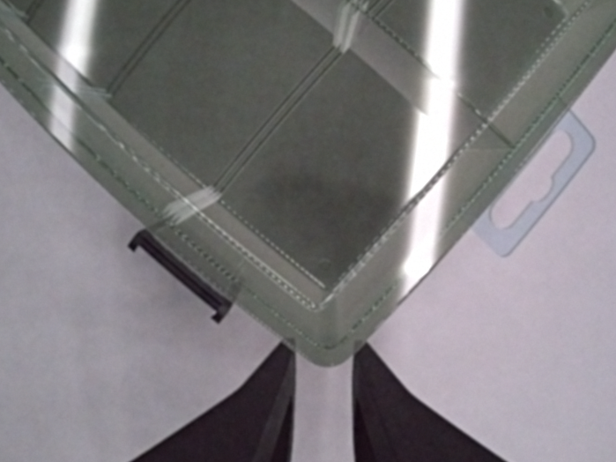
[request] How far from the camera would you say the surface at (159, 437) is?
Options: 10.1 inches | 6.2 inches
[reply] 6.2 inches
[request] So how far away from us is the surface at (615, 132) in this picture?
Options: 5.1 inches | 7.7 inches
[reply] 5.1 inches
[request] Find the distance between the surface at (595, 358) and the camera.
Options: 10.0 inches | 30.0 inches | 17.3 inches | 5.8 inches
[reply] 5.8 inches
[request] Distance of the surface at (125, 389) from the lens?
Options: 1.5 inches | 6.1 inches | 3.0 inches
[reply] 6.1 inches
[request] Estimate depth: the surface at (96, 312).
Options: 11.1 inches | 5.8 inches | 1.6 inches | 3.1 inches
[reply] 5.8 inches
